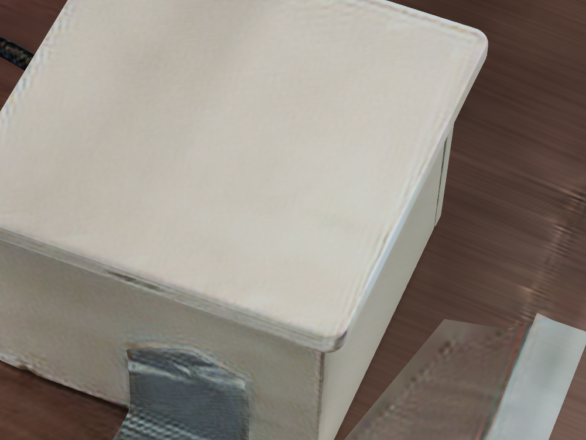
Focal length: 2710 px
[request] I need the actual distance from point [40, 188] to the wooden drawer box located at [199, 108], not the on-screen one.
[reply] About 6.8 cm
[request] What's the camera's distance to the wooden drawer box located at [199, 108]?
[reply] About 99.7 cm
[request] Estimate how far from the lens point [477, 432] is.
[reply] About 104.1 cm
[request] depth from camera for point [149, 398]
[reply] About 102.8 cm
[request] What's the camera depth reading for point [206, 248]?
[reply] About 95.9 cm
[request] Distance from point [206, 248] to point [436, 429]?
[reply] About 13.8 cm
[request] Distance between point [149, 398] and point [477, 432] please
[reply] About 12.7 cm
